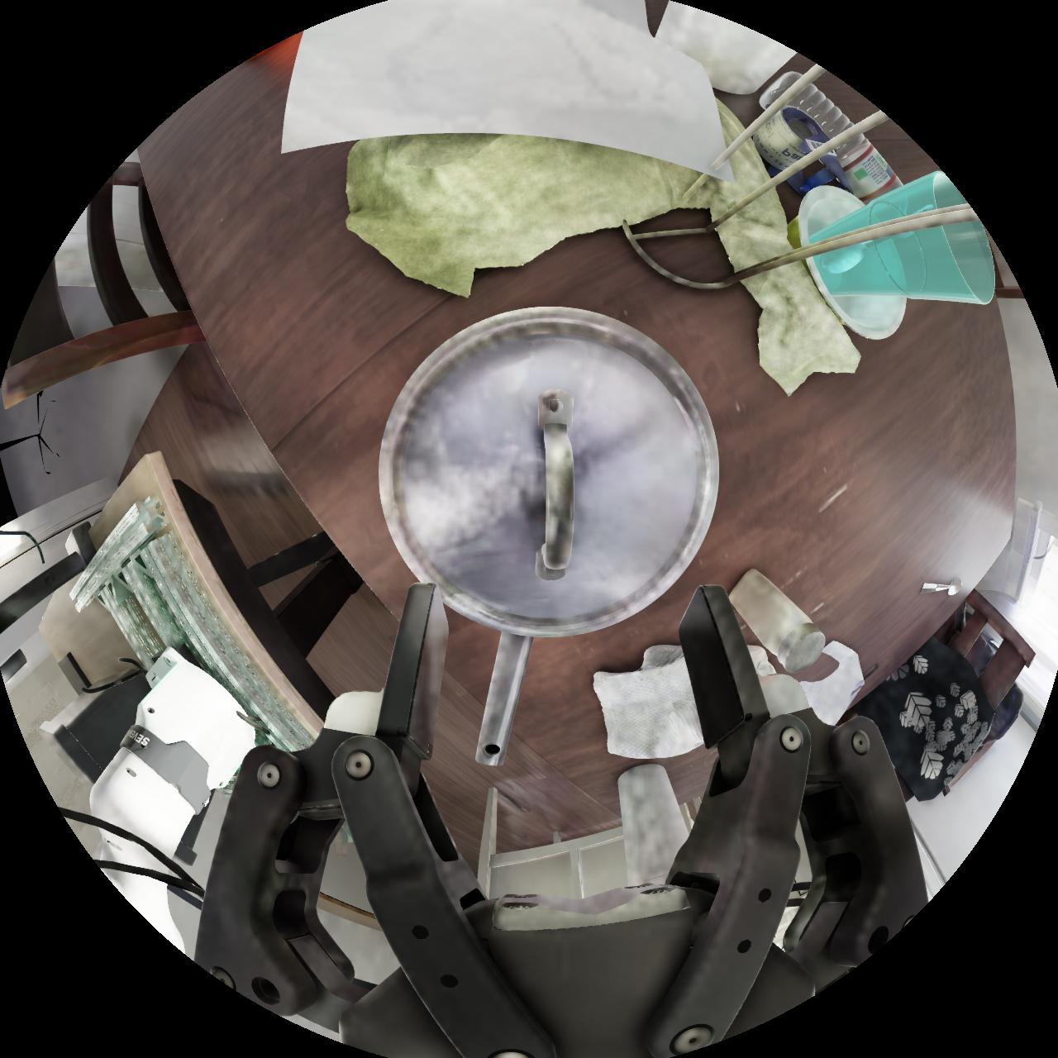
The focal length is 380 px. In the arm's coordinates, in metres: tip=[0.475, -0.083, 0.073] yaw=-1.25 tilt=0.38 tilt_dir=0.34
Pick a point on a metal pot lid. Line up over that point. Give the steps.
Metal pot lid: pixel (579, 534)
Where the gripper would land: (555, 512)
Gap right in the image ≈ 0.017 m
Gap up in the image ≈ -0.029 m
Image right, in the arm's axes = (cos(yaw), sin(yaw)) = (cos(-1.25), sin(-1.25)) = (0.315, -0.949)
Image up, in the arm's axes = (-sin(yaw), cos(yaw)) = (0.949, 0.315)
Move = gap right * image right + gap up * image up = 0.017 * (0.315, -0.949) + (-0.029) * (0.949, 0.315) = (-0.022, -0.025) m
Target = tip + move = (0.475, -0.083) + (-0.022, -0.025) = (0.453, -0.108) m
Length of the move = sqrt((-0.022)^2 + (-0.025)^2) = 0.033 m
Already lined up (within 0.02 m)? 0.033 >= 0.02, so no
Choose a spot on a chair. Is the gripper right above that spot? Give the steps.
Chair: pixel (157, 330)
Where the gripper would land: (555, 512)
Gap right in the image ≈ -0.381 m
Gap up in the image ≈ 0.156 m
Image right, in the arm's axes = (cos(yaw), sin(yaw)) = (cos(-1.25), sin(-1.25)) = (0.315, -0.949)
Image up, in the arm's axes = (-sin(yaw), cos(yaw)) = (0.949, 0.315)
Move = gap right * image right + gap up * image up = -0.381 * (0.315, -0.949) + 0.156 * (0.949, 0.315) = (0.028, 0.411) m
Target = tip + move = (0.475, -0.083) + (0.028, 0.411) = (0.503, 0.328) m
Length of the move = sqrt(0.028^2 + 0.411^2) = 0.412 m
Lined up (within 0.02 m)? 0.412 >= 0.02, so no
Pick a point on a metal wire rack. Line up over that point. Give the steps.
Metal wire rack: pixel (811, 250)
Where the gripper would land: (555, 512)
Gap right in the image ≈ 0.140 m
Gap up in the image ≈ 0.145 m
Image right, in the arm's axes = (cos(yaw), sin(yaw)) = (cos(-1.25), sin(-1.25)) = (0.315, -0.949)
Image up, in the arm's axes = (-sin(yaw), cos(yaw)) = (0.949, 0.315)
Move = gap right * image right + gap up * image up = 0.140 * (0.315, -0.949) + 0.145 * (0.949, 0.315) = (0.182, -0.087) m
Target = tip + move = (0.475, -0.083) + (0.182, -0.087) = (0.657, -0.170) m
Length of the move = sqrt(0.182^2 + (-0.087)^2) = 0.202 m
Already lined up (within 0.02 m)? 0.202 >= 0.02, so no
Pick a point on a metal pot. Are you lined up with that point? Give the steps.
Metal pot: pixel (494, 736)
Where the gripper would land: (555, 512)
Gap right in the image ≈ -0.036 m
Gap up in the image ≈ -0.187 m
Image right, in the arm's axes = (cos(yaw), sin(yaw)) = (cos(-1.25), sin(-1.25)) = (0.315, -0.949)
Image up, in the arm's axes = (-sin(yaw), cos(yaw)) = (0.949, 0.315)
Move = gap right * image right + gap up * image up = -0.036 * (0.315, -0.949) + (-0.187) * (0.949, 0.315) = (-0.189, -0.025) m
Target = tip + move = (0.475, -0.083) + (-0.189, -0.025) = (0.286, -0.108) m
Length of the move = sqrt((-0.189)^2 + (-0.025)^2) = 0.191 m
Lined up (within 0.02 m)? 0.191 >= 0.02, so no
